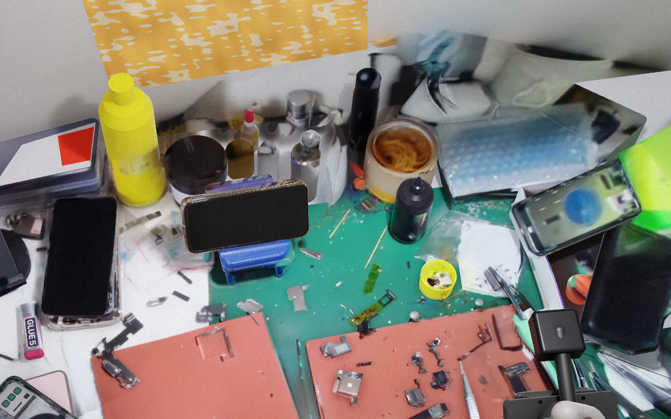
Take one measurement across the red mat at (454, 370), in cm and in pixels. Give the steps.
Actual size ~ 24.6 cm
Edge pixels: (315, 396), (533, 356)
Size in the image = sqrt((533 - 315)**2 + (396 - 356)**2) = 222 px
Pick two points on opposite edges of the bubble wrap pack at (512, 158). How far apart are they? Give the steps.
Actual size ~ 17.2 cm
Edge pixels: (438, 169), (577, 149)
Size in the image = sqrt((577 - 438)**2 + (169 - 149)**2) = 140 px
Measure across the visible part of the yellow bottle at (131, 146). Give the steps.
Actual size ~ 5.6 cm
Edge pixels: (106, 150), (157, 142)
Size in the image = sqrt((157 - 106)**2 + (150 - 142)**2) = 52 px
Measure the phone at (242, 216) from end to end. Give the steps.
Actual size ~ 13.8 cm
Edge pixels: (182, 226), (307, 206)
Size in the image = sqrt((307 - 182)**2 + (226 - 206)**2) = 127 px
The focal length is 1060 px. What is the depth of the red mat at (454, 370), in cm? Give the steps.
Depth = focal length * actual size / size in the image = 1060 * 24.6 / 222 = 117.5 cm
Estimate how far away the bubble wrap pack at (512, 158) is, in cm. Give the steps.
Depth = focal length * actual size / size in the image = 1060 * 17.2 / 140 = 130.2 cm
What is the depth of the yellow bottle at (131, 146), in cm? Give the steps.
Depth = focal length * actual size / size in the image = 1060 * 5.6 / 52 = 114.2 cm
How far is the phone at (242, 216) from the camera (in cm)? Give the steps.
Depth = focal length * actual size / size in the image = 1060 * 13.8 / 127 = 115.2 cm
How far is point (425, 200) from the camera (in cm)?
118.4
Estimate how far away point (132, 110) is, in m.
1.118
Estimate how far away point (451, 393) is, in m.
1.143
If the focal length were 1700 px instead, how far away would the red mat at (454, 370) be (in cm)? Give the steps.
Depth = focal length * actual size / size in the image = 1700 * 24.6 / 222 = 188.4 cm
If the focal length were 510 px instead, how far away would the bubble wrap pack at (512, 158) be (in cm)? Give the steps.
Depth = focal length * actual size / size in the image = 510 * 17.2 / 140 = 62.7 cm
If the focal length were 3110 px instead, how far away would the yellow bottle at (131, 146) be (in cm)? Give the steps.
Depth = focal length * actual size / size in the image = 3110 * 5.6 / 52 = 334.9 cm
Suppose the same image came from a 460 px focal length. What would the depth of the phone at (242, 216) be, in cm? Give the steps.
Depth = focal length * actual size / size in the image = 460 * 13.8 / 127 = 50.0 cm
